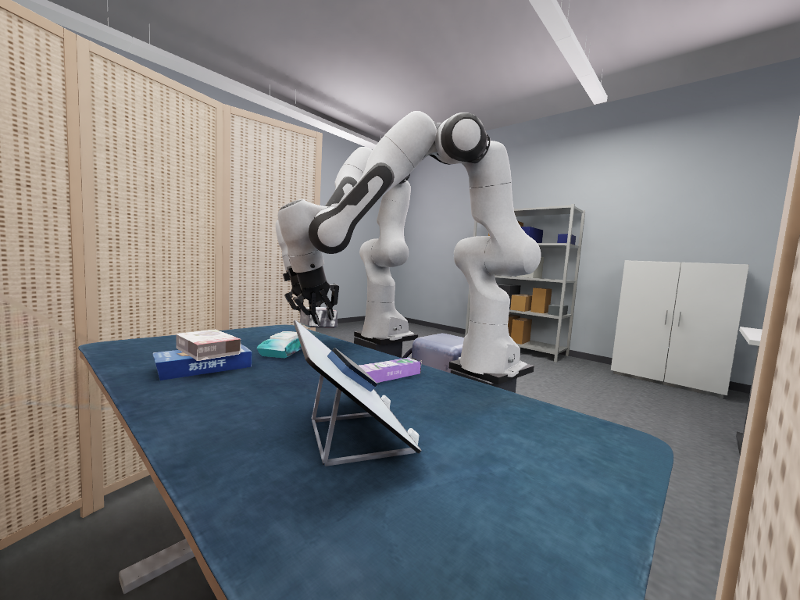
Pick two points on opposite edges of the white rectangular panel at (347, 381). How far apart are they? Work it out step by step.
Physical size ≈ 25.2 cm
Opposite edges: (298, 337), (421, 449)
Apparent size = √((421 - 298)² + (449 - 337)²) = 166 px
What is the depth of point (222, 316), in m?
1.705
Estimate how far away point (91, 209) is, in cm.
122.0
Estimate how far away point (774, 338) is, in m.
0.186
